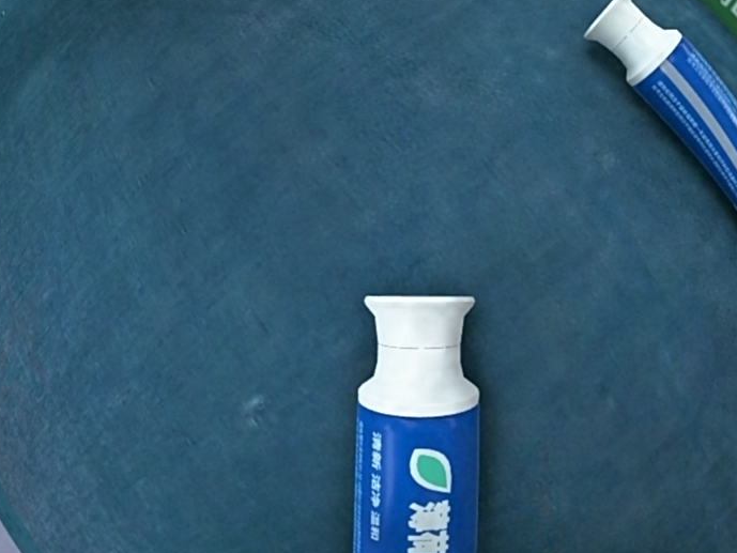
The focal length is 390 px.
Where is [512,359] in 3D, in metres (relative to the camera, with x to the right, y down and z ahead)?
(0.052, 0.030, 0.132)

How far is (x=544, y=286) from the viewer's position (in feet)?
0.441

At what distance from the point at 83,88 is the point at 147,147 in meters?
0.077

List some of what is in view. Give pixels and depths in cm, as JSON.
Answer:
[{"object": "toothpaste tube", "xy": [421, 486], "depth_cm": 9.6}]

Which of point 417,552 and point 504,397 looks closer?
point 417,552

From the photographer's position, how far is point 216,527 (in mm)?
132

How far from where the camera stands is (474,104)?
14.5 cm

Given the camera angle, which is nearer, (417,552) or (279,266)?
(417,552)

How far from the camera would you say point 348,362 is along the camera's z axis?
136 millimetres

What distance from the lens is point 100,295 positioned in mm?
147

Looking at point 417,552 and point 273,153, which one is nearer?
point 417,552

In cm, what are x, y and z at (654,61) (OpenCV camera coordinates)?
(11.2, -9.1, 11.2)

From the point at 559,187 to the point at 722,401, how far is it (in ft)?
0.421

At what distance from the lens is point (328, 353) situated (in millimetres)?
137

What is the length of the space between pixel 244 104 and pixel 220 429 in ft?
0.436

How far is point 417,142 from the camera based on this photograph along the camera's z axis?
0.472ft

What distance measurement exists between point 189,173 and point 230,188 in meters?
0.022

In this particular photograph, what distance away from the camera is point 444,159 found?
142 mm
